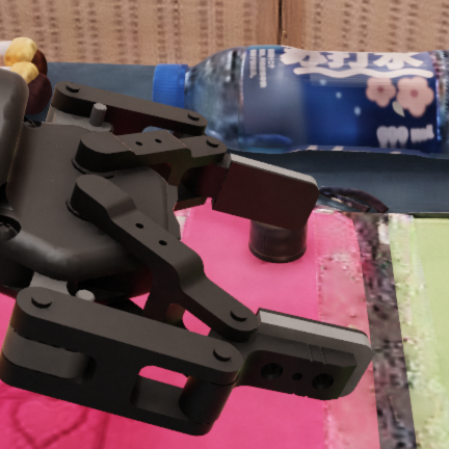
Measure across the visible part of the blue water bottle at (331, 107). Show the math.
Actual span ≈ 6.3 cm
Endpoints: (331, 150), (333, 51)
Span in the image = sqrt((333 - 331)^2 + (150 - 51)^2) = 99 px
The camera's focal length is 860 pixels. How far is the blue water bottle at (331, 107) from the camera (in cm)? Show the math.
Depth = focal length * actual span / span in the image = 860 * 6.3 / 99 = 54.7 cm
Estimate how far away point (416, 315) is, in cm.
43.4
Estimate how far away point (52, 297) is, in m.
0.216
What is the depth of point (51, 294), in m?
0.217
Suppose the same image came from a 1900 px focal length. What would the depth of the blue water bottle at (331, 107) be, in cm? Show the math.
Depth = focal length * actual span / span in the image = 1900 * 6.3 / 99 = 120.9 cm
